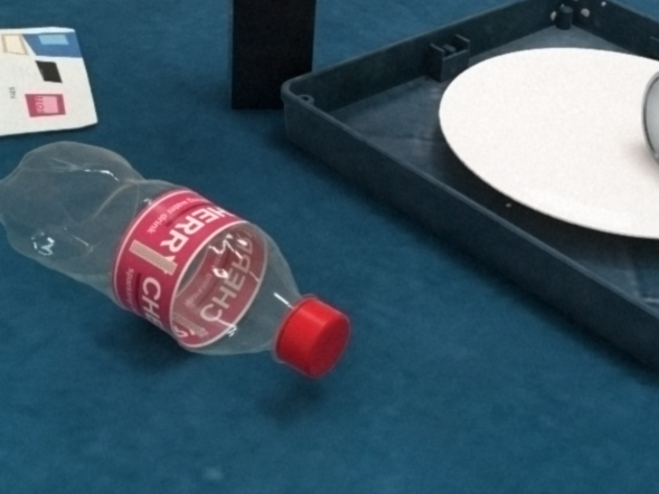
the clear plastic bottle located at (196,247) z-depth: 48 centimetres
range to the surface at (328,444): 47 centimetres
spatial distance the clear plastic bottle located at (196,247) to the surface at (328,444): 10 centimetres
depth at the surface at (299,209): 61 centimetres
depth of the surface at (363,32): 78 centimetres
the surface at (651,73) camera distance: 72 centimetres
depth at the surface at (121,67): 72 centimetres
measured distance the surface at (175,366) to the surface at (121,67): 28 centimetres
